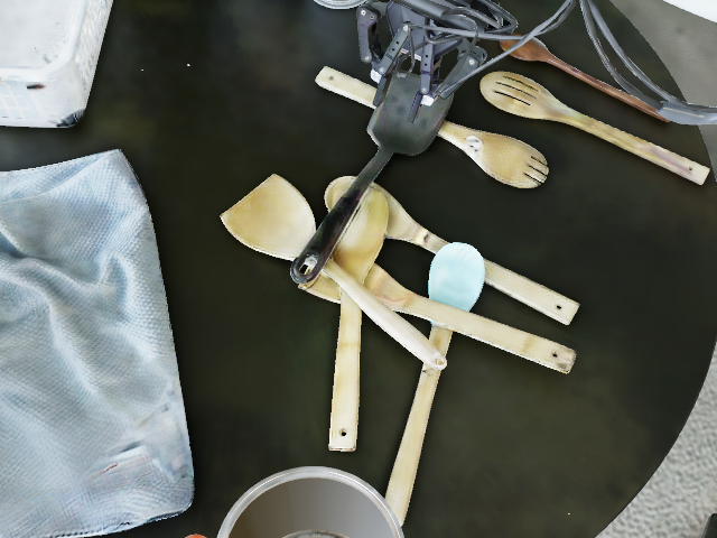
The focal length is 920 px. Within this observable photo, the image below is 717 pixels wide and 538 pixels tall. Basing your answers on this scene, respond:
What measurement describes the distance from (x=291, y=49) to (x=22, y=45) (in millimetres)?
335

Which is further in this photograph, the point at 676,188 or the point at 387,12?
the point at 676,188

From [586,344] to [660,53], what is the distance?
1.448 metres

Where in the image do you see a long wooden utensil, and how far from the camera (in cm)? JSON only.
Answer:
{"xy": [428, 309], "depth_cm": 95.1}

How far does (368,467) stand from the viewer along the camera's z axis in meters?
0.884

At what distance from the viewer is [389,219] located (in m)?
1.018

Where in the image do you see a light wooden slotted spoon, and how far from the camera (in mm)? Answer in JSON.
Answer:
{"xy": [697, 173], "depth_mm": 1060}

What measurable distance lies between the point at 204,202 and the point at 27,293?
215mm

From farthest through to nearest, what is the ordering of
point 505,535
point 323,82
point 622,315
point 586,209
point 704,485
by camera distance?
point 704,485 > point 323,82 > point 586,209 > point 622,315 > point 505,535

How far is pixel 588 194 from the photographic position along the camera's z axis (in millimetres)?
1051

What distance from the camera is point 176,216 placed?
1024 mm

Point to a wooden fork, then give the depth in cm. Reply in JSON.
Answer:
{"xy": [510, 154], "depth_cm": 106.5}

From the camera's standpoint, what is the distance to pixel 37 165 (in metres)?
1.056

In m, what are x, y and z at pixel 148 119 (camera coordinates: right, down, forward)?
(-0.250, -0.178, 1.093)

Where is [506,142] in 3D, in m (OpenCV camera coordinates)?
(0.174, -0.148, 1.075)

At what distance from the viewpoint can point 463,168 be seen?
41.96 inches

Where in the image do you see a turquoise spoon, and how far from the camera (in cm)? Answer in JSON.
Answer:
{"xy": [426, 388], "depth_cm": 91.7}

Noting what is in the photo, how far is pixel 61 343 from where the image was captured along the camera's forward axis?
92.0 centimetres

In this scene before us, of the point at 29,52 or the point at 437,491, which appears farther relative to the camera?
the point at 29,52

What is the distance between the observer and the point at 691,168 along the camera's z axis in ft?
3.498

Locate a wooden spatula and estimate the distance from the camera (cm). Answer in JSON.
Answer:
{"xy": [277, 226], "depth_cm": 100.8}

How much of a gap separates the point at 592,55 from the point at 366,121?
30.6 centimetres
